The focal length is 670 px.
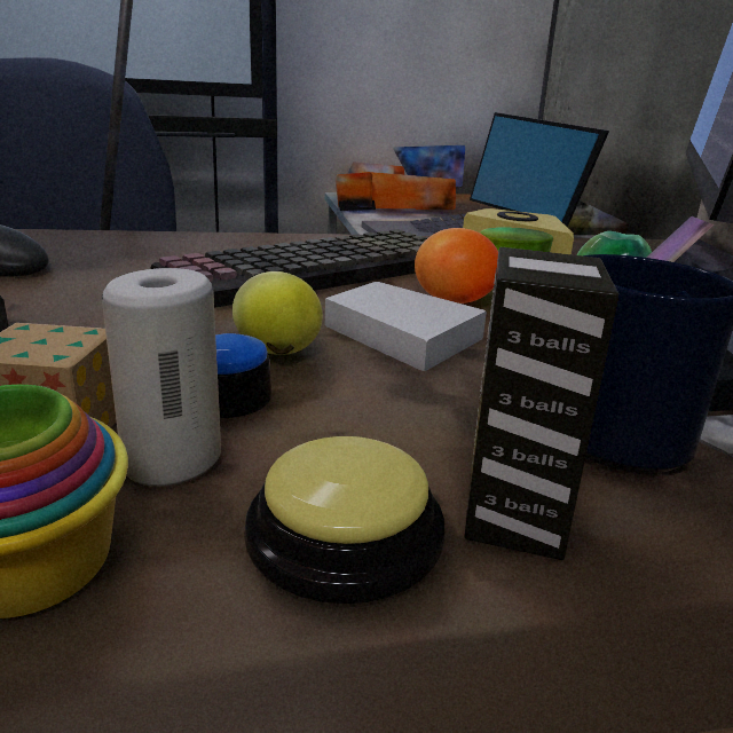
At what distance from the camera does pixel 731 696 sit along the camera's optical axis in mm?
230

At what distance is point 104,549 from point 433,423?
0.651 feet

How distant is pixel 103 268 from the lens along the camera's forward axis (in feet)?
2.16

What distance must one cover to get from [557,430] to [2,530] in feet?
0.67

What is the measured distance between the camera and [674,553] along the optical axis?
29.9 cm

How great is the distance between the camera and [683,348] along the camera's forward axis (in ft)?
1.05

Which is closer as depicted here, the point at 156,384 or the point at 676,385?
the point at 156,384

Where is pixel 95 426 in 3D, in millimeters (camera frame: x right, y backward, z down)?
(-111, -275, 25)

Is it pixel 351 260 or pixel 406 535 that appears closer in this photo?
pixel 406 535

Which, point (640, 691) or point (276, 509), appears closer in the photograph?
point (640, 691)

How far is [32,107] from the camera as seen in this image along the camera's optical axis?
1.17 meters

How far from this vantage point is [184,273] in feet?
1.06

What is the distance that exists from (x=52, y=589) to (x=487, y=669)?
0.16 meters

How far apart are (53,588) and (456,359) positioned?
316 mm

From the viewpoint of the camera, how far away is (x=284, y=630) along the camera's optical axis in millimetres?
248

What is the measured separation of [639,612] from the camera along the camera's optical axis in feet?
0.87

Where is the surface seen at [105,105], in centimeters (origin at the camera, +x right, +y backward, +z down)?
(-45.3, -117.2, -45.3)
